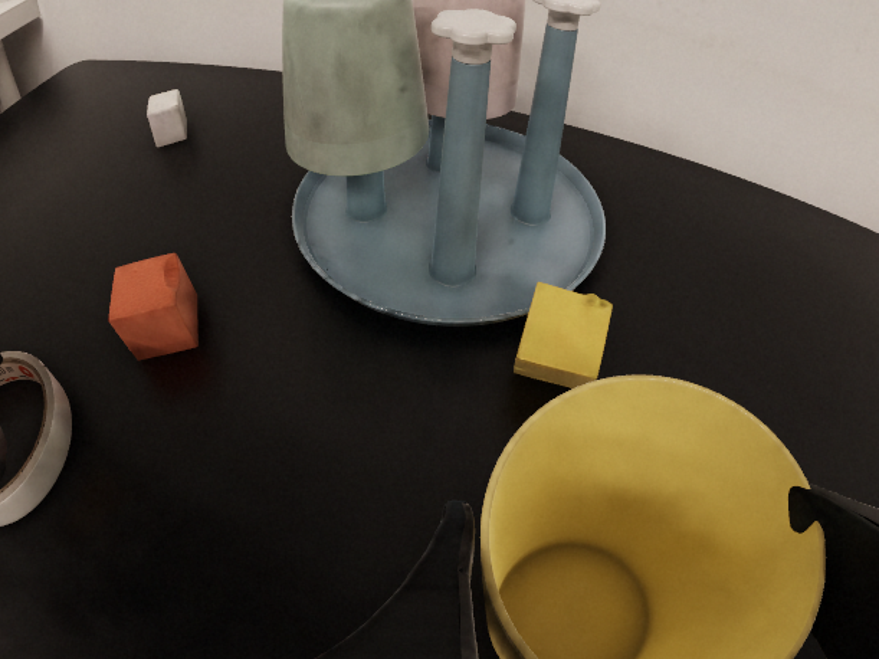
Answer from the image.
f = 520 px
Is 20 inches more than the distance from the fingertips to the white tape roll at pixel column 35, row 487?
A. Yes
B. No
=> A. Yes
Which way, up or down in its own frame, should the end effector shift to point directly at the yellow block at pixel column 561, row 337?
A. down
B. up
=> B. up
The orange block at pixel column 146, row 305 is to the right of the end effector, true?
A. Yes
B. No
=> B. No
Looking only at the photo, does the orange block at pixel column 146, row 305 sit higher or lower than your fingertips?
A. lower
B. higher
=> B. higher
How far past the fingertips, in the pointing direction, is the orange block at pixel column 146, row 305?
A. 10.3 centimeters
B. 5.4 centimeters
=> A. 10.3 centimeters
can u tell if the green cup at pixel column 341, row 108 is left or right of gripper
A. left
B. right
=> A. left
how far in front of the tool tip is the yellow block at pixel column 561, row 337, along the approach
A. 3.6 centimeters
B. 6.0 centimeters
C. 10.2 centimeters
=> C. 10.2 centimeters
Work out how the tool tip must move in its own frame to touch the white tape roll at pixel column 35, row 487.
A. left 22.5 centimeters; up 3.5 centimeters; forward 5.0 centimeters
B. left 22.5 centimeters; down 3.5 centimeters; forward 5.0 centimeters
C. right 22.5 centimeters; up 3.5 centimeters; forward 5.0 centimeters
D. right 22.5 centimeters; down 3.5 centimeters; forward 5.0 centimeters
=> B. left 22.5 centimeters; down 3.5 centimeters; forward 5.0 centimeters
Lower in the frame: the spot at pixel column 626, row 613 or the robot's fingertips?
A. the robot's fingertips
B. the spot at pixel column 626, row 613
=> B. the spot at pixel column 626, row 613
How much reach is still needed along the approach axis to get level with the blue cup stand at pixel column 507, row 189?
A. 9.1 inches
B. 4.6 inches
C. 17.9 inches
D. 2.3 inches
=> A. 9.1 inches
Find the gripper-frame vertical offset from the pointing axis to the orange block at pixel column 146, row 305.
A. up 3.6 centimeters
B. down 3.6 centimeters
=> A. up 3.6 centimeters
